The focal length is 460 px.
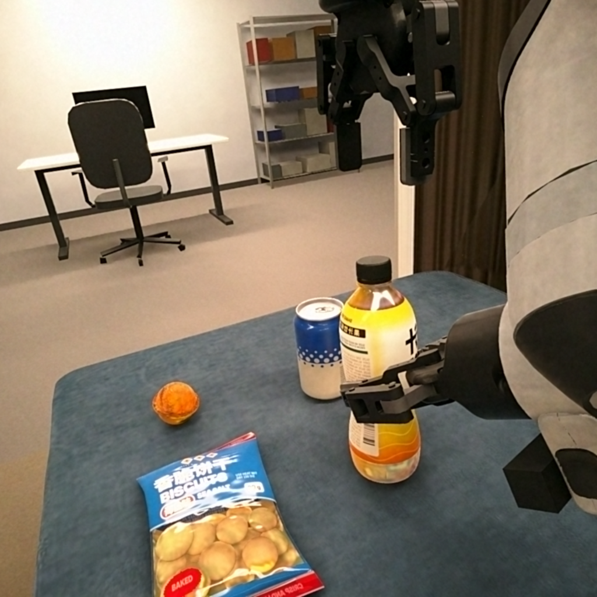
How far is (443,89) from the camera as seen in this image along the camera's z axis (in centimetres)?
28.1

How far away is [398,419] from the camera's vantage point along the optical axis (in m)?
0.307

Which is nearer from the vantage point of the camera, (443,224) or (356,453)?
(356,453)

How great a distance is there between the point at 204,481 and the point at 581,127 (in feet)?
1.271

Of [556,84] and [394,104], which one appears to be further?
[394,104]

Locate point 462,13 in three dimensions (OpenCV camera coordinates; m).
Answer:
(0.374, -0.651, 1.048)

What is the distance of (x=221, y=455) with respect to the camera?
17.80 inches

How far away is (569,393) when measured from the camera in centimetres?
16.2

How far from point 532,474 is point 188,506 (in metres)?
0.273

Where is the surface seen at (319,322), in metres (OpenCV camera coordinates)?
(0.024, 0.027, 0.512)

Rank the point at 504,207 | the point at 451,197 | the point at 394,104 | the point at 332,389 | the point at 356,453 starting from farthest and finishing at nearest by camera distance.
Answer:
the point at 451,197 > the point at 504,207 > the point at 332,389 > the point at 356,453 > the point at 394,104

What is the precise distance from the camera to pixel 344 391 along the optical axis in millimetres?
388

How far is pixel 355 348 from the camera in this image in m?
0.378

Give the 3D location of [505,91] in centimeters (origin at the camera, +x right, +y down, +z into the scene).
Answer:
(9.4, -9.4, 20.8)

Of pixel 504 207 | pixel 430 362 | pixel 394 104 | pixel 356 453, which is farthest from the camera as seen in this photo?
pixel 504 207

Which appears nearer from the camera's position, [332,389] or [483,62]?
[332,389]

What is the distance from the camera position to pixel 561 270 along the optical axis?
5.69 inches

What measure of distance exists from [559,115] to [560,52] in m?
0.028

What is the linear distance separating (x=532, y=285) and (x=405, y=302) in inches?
8.85

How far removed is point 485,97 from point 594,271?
3.626 ft

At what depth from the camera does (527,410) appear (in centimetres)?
26.1

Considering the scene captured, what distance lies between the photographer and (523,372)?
0.252 m
